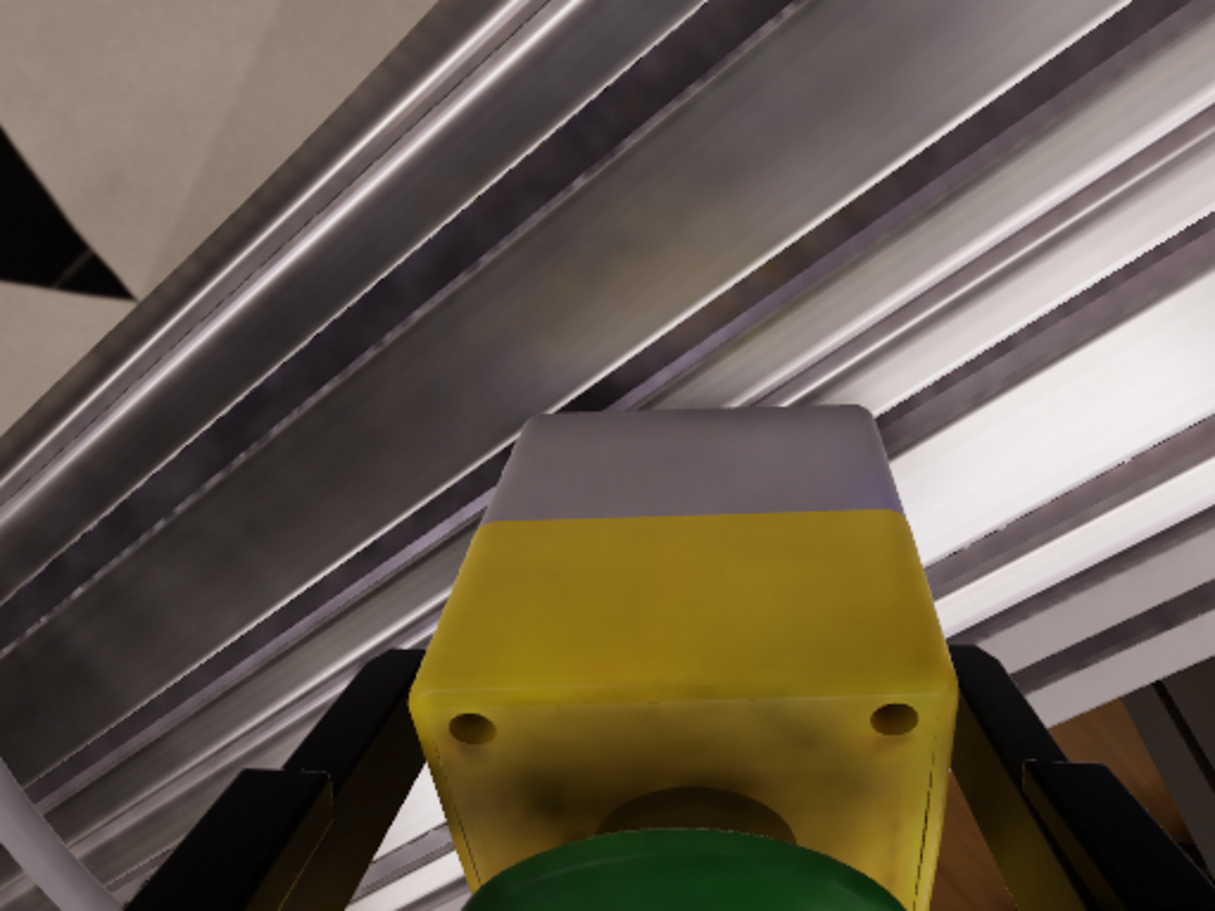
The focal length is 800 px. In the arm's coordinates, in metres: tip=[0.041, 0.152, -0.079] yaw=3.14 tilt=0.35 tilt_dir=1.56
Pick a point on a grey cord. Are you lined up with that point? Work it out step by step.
Grey cord: at (22, 826)
Where the gripper would land: (691, 655)
Error right in the picture ≈ -0.156 m
Error up in the picture ≈ -0.068 m
Picture right, in the arm's axes = (cos(yaw), sin(yaw)) = (cos(3.14), sin(3.14)) = (-1.000, 0.002)
Picture up, in the arm's axes = (-sin(yaw), cos(yaw)) = (-0.002, -1.000)
Move = error right * picture right + error up * picture up = -0.156 * (-1.000, 0.002) + (-0.068) * (-0.002, -1.000) = (0.156, 0.068) m
Goal = tip + move = (0.041, 0.152) + (0.156, 0.068) = (0.197, 0.220) m
Distance to move = sqrt(0.156^2 + 0.068^2) = 0.170 m
Lined up (within 0.02 m)? 0.170 >= 0.02, so no
